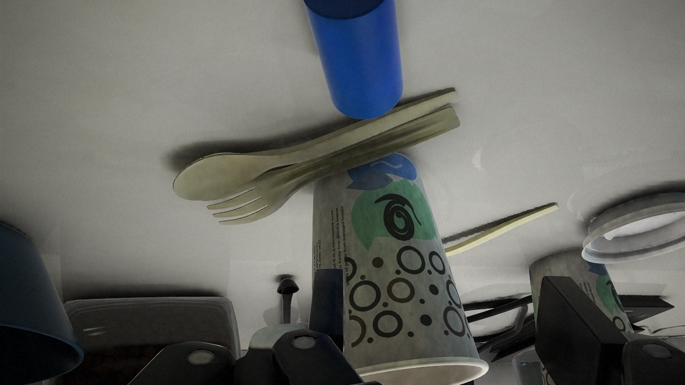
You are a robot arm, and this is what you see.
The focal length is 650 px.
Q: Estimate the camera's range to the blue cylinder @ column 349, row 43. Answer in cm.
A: 21.1 cm
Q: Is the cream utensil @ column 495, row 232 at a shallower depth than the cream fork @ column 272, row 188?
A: no
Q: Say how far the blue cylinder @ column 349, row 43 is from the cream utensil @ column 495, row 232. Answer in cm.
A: 26.8 cm
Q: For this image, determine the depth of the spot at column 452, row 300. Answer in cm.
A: 30.6 cm
